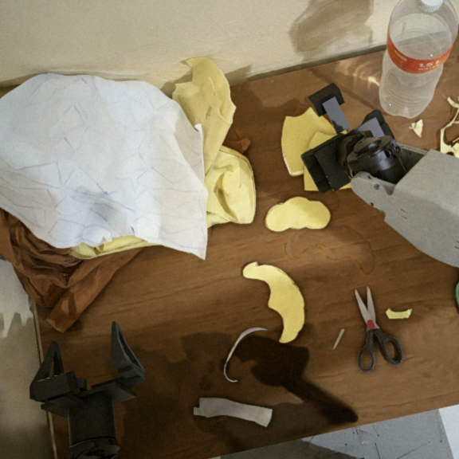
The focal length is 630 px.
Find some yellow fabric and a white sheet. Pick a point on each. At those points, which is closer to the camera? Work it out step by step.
Yellow fabric: at (205, 89), depth ~ 98.4 cm
White sheet: at (61, 182), depth ~ 85.8 cm
Compare the depths: 85.8 < 98.4
Closer: white sheet
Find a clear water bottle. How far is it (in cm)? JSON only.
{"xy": [417, 62], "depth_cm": 79.6}
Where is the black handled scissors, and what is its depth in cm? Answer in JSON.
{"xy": [371, 315], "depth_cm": 99.2}
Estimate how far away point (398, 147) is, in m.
0.784
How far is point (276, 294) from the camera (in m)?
1.004
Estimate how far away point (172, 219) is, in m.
0.971
